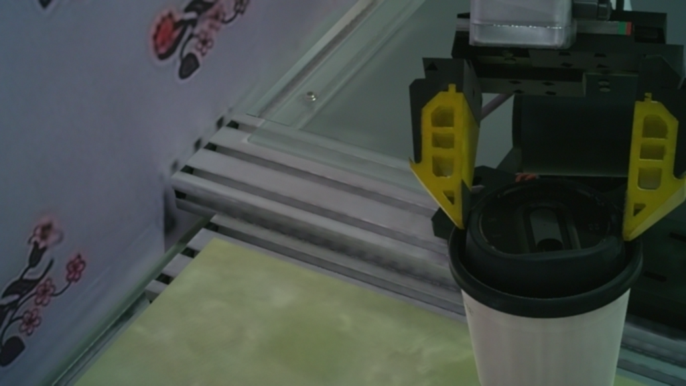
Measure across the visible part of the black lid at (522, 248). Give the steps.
Physical size ≈ 8.9 cm
Edge pixels: (448, 248), (642, 248)
Size in the image = 642 − 448 = 194 px
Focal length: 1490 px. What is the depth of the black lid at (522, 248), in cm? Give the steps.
Distance = focal length × physical size / size in the image = 1490 × 8.9 / 194 = 68.4 cm
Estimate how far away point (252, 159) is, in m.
1.117
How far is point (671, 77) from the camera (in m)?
0.661
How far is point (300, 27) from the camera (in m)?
1.213
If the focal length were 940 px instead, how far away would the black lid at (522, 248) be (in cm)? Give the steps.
Distance = focal length × physical size / size in the image = 940 × 8.9 / 194 = 43.1 cm
